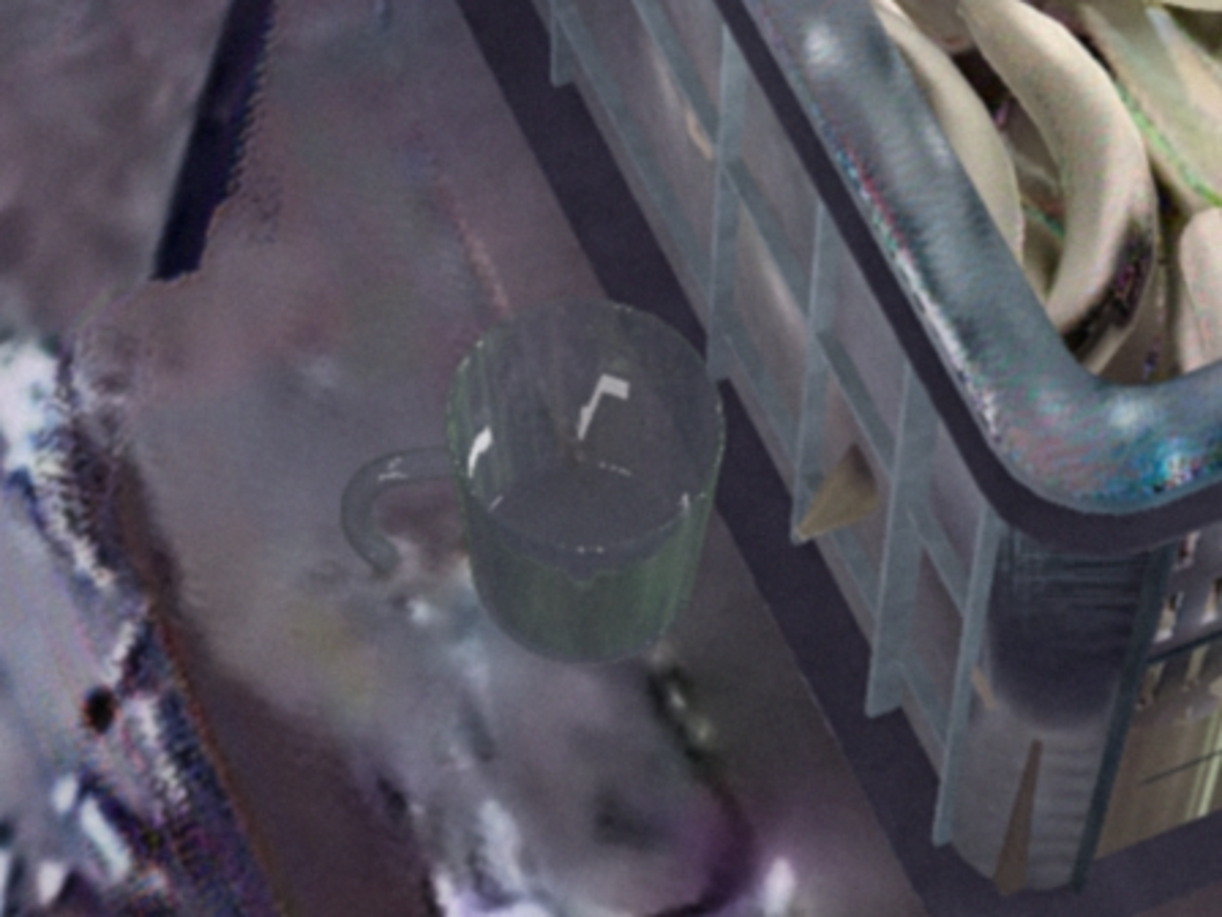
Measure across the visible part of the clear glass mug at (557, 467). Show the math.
Physical size ≈ 10.1 cm
Edges: (485, 605), (640, 311)
Size in the image = √((640 - 485)² + (605 - 311)²) = 332 px
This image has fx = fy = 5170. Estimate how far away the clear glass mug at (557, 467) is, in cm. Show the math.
Depth = focal length × physical size / size in the image = 5170 × 10.1 / 332 = 157.3 cm
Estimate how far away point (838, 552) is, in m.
1.509
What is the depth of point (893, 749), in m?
1.497
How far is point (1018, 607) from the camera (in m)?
1.338
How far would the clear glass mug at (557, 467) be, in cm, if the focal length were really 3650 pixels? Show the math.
Depth = focal length × physical size / size in the image = 3650 × 10.1 / 332 = 111.0 cm
